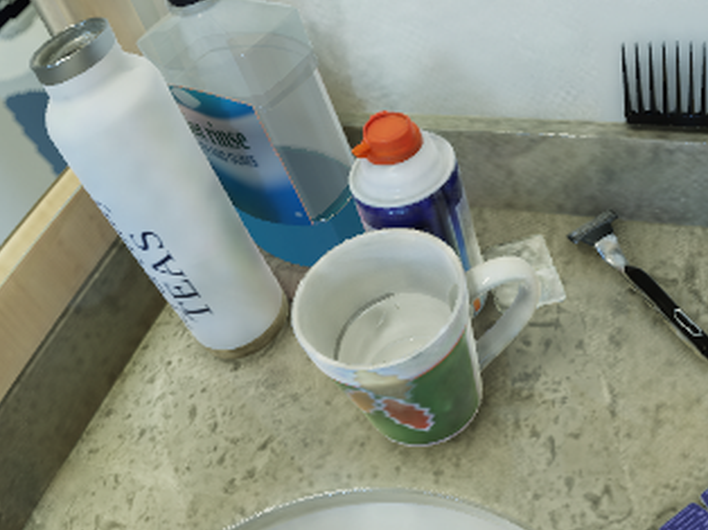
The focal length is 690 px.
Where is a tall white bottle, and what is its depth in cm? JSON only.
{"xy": [93, 98], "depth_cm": 34.3}
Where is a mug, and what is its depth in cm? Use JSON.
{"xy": [411, 386], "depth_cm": 33.4}
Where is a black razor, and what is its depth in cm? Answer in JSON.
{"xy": [612, 253], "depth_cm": 45.4}
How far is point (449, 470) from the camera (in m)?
0.379
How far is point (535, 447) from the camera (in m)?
0.375
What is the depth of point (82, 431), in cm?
46.3
